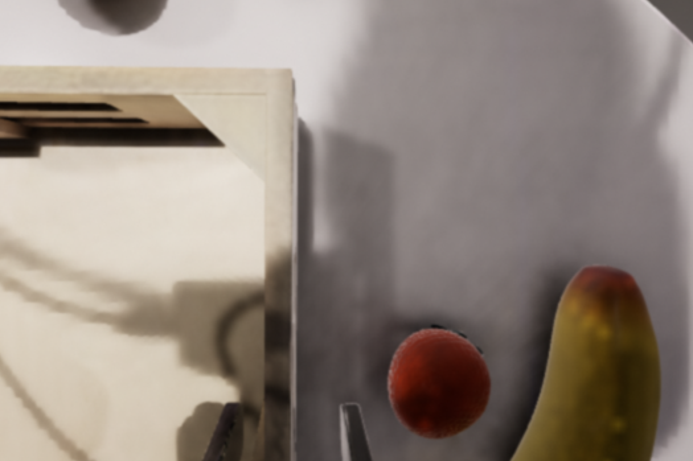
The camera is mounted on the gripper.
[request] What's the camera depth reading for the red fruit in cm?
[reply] 10.9 centimeters.
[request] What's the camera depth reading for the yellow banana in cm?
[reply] 12.1 centimeters.
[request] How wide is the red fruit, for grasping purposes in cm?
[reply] 4.0 centimeters.
